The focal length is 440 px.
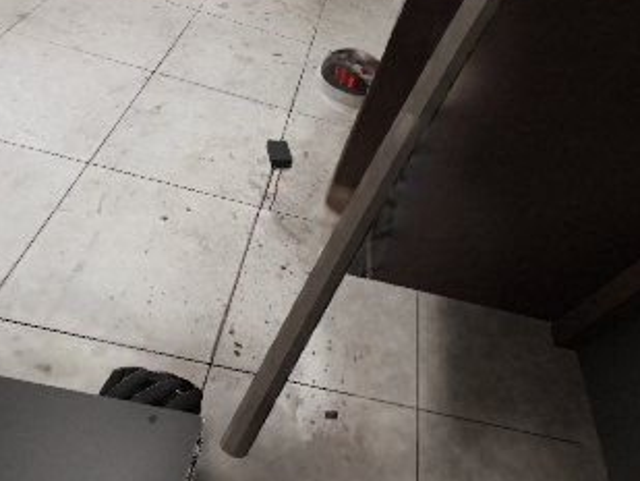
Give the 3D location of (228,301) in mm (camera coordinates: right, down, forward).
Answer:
(-198, 137, 970)

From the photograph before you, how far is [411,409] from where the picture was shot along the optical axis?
35.68 inches

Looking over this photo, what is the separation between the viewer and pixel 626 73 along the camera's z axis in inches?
24.59

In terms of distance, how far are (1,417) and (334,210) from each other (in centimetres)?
62.6

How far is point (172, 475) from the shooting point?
0.517 metres

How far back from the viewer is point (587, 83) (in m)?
0.644

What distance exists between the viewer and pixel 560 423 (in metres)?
0.958

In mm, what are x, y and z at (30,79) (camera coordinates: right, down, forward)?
(-802, -442, 1260)

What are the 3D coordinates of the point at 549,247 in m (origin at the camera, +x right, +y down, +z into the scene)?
(0.489, 0.018, 0.918)

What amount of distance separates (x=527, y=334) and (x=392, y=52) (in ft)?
2.607

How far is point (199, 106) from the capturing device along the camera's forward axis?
134.9 centimetres

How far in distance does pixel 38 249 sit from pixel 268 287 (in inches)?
19.29

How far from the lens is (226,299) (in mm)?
972

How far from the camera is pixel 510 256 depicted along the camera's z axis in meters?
0.955

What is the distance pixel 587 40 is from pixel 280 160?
31.49 inches

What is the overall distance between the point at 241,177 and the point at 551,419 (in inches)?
37.82

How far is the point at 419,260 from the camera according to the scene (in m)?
1.008

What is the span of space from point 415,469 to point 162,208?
0.809 metres
